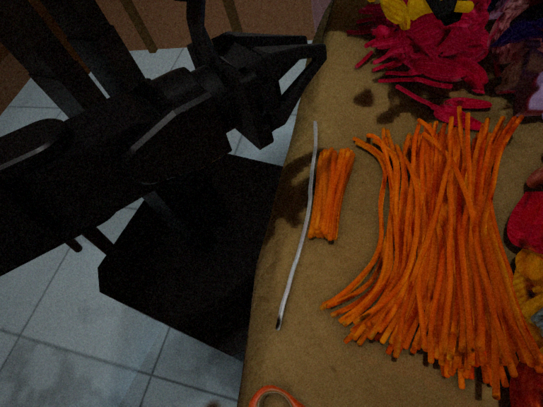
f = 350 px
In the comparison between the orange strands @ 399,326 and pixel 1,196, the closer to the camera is pixel 1,196.
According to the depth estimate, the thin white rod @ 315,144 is 540 mm from the camera.
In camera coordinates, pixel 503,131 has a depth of 435 mm.
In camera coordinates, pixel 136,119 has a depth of 249 mm.
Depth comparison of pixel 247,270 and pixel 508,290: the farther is pixel 247,270.
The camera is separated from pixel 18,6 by 466 mm.
